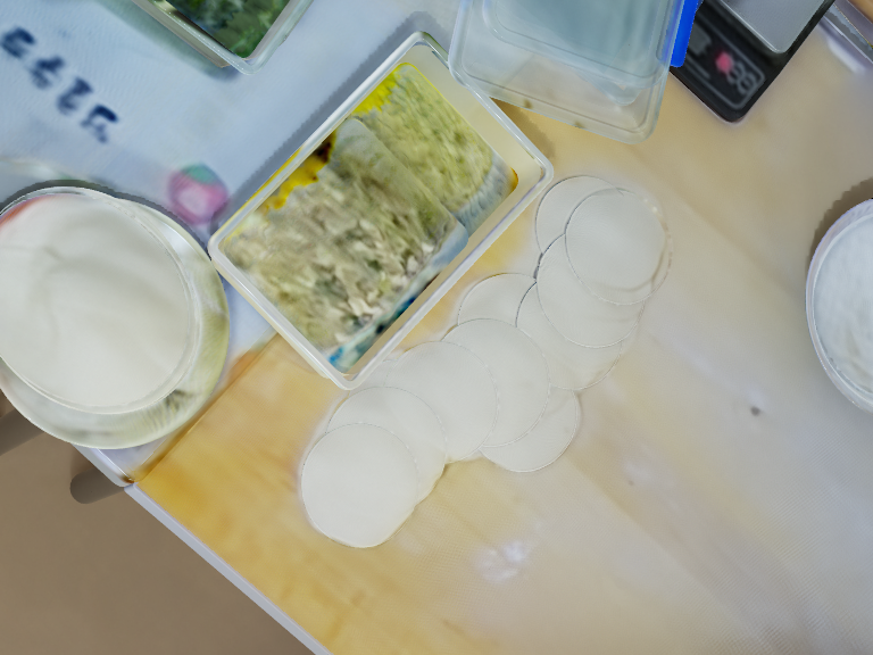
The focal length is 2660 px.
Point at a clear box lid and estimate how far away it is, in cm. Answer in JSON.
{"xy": [570, 104], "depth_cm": 241.7}
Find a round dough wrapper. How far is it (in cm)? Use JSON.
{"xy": [515, 416], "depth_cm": 245.1}
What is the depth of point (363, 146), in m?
2.391
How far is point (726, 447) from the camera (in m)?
2.525
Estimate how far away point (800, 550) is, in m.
2.536
